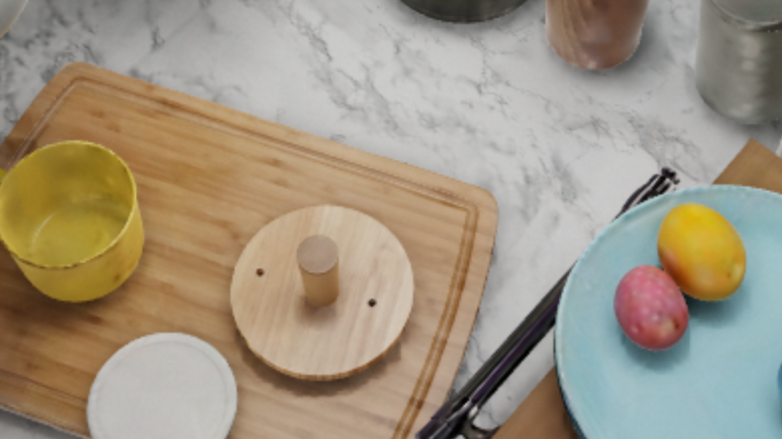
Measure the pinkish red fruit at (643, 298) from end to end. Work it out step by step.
Actual span ≈ 5.9 cm
Edge pixels: (626, 272), (673, 344)
Apparent span = sqrt((673 - 626)^2 + (344 - 272)^2) = 86 px
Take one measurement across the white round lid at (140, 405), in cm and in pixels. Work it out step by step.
Actual span ≈ 11.4 cm
Edge pixels: (86, 405), (236, 405)
Apparent span = 236 - 86 = 150 px
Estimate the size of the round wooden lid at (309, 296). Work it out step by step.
Actual span ≈ 14.2 cm
Edge pixels: (236, 321), (410, 263)
Apparent span = sqrt((410 - 236)^2 + (321 - 263)^2) = 183 px
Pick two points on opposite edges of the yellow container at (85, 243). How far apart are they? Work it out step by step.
Actual span ≈ 12.4 cm
Edge pixels: (53, 144), (82, 300)
Apparent span = sqrt((82 - 53)^2 + (300 - 144)^2) = 159 px
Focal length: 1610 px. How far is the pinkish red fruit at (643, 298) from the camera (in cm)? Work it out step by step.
Depth = focal length * actual span / apparent span = 1610 * 5.9 / 86 = 110.5 cm
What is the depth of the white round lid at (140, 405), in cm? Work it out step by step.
Depth = focal length * actual span / apparent span = 1610 * 11.4 / 150 = 122.4 cm
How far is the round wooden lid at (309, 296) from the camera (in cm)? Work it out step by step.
Depth = focal length * actual span / apparent span = 1610 * 14.2 / 183 = 124.9 cm
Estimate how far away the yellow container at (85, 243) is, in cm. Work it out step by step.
Depth = focal length * actual span / apparent span = 1610 * 12.4 / 159 = 125.6 cm
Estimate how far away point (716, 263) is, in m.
1.122
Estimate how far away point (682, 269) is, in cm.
112.9
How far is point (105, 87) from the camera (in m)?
1.396
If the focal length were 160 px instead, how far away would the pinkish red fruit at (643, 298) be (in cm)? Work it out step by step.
Depth = focal length * actual span / apparent span = 160 * 5.9 / 86 = 11.0 cm
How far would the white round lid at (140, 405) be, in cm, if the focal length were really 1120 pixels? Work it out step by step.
Depth = focal length * actual span / apparent span = 1120 * 11.4 / 150 = 85.1 cm
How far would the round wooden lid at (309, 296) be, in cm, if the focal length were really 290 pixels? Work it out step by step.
Depth = focal length * actual span / apparent span = 290 * 14.2 / 183 = 22.5 cm
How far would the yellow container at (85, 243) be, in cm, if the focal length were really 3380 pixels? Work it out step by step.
Depth = focal length * actual span / apparent span = 3380 * 12.4 / 159 = 263.6 cm
